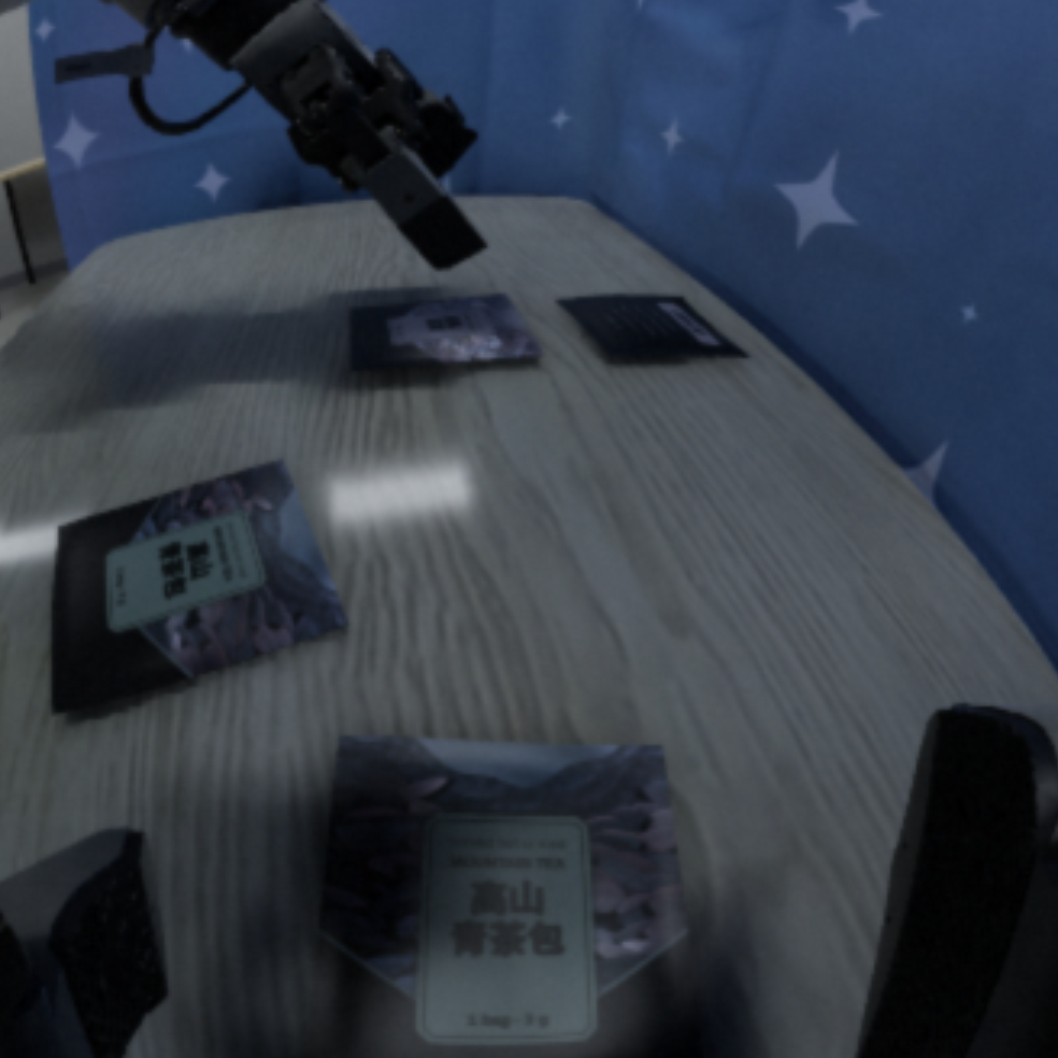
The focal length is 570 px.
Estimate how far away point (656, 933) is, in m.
0.098
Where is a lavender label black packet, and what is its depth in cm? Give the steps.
Position in the image: (414, 330)
Edge pixels: (349, 339), (525, 324)
Size in pixels = sqrt((525 - 349)^2 + (339 - 324)^2) = 177 px
Physical size: about 8.9 cm
Depth = focal length * physical size / size in pixels = 570 * 8.9 / 177 = 28.7 cm
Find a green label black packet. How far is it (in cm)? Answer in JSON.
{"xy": [566, 904], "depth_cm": 10.1}
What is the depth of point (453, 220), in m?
0.188
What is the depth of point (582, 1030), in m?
0.081
